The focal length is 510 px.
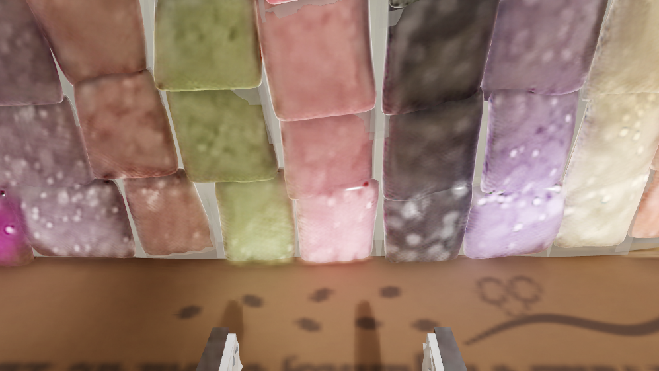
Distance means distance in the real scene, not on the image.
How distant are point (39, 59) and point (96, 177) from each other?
0.056 meters

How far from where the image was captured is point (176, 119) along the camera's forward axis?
21.2 cm

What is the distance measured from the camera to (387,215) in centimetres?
24.4

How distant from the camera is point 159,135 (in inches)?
8.46

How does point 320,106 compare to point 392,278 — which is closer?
point 320,106

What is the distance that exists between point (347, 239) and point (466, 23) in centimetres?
11.7

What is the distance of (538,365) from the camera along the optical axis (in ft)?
0.697

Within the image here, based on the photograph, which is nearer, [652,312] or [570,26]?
[570,26]

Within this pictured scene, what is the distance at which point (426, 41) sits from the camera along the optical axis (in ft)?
0.618

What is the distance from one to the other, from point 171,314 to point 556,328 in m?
0.174

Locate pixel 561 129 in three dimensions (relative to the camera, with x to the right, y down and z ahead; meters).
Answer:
(0.096, -0.023, 0.212)

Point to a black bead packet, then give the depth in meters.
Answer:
(393, 16), 0.189 meters

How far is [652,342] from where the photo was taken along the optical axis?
21.9 cm

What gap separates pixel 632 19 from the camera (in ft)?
0.613

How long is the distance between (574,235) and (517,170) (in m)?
0.059

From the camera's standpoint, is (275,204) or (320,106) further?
(275,204)

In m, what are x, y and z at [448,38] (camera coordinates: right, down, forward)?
(0.043, -0.054, 0.187)

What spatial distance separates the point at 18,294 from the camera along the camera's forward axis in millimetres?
245
